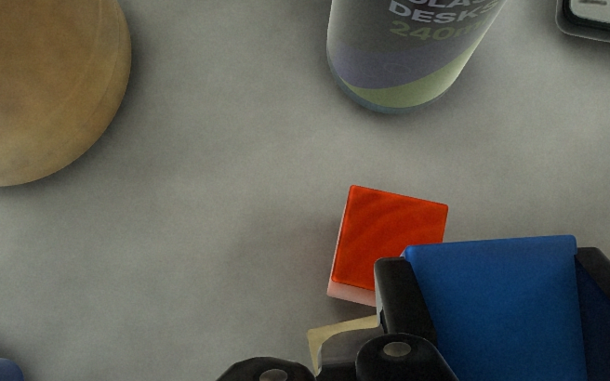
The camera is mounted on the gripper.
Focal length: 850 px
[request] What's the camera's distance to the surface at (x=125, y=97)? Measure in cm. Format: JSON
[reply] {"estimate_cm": 31.4}
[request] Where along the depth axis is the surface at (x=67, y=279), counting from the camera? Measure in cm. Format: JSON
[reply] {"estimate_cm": 30.0}
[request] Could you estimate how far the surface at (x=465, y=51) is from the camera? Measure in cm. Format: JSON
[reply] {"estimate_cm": 25.8}
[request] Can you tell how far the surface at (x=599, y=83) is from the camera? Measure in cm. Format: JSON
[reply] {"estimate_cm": 31.3}
